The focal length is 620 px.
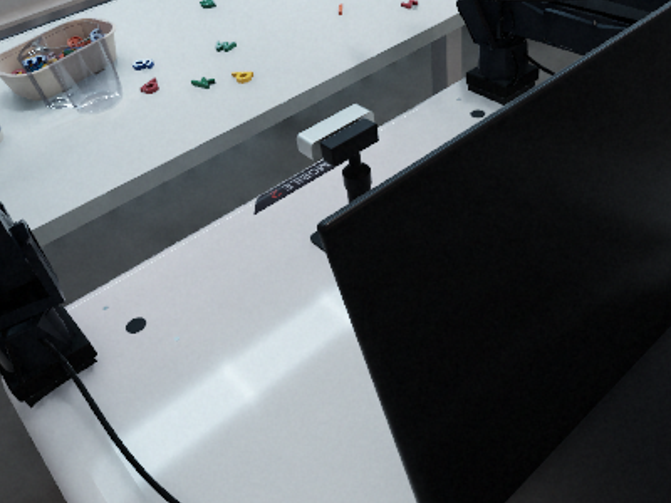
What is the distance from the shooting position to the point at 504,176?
299 mm

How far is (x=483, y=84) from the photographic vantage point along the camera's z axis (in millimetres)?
774

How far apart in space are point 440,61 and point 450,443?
1190mm

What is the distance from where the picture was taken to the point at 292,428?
1.573 ft

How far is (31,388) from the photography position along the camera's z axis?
52.4 centimetres

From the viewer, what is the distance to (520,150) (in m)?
0.300

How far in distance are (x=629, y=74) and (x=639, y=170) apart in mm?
66

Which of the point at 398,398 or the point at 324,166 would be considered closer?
the point at 398,398

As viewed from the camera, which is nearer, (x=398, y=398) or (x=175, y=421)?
(x=398, y=398)

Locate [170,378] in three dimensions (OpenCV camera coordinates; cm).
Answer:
(-13.8, 10.7, 53.2)

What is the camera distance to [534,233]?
32.7cm

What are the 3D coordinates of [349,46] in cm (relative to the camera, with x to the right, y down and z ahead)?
(2.3, -31.2, 94.6)

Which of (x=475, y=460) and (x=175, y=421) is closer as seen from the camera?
(x=475, y=460)

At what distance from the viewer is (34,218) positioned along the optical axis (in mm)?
727

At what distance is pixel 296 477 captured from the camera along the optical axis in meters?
0.450

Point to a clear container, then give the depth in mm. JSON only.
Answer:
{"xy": [78, 59], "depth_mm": 826}

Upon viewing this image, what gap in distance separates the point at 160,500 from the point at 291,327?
6.78 inches

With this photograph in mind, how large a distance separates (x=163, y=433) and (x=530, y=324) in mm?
302
